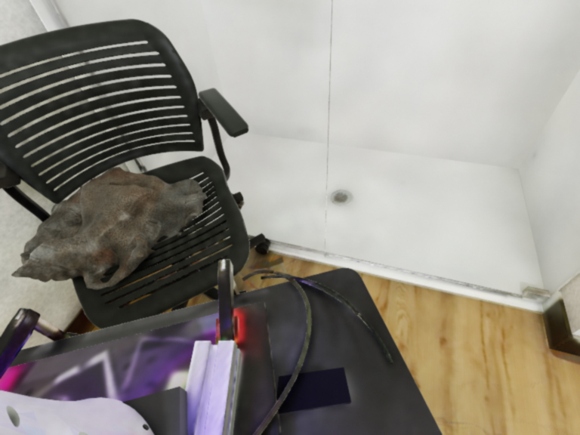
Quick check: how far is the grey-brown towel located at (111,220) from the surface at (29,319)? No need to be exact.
around 0.40 meters
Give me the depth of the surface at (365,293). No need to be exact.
around 0.40 meters
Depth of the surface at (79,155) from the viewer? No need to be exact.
around 0.82 meters
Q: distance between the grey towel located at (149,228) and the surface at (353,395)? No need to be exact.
around 0.66 meters
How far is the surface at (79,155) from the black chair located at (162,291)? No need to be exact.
around 0.43 meters
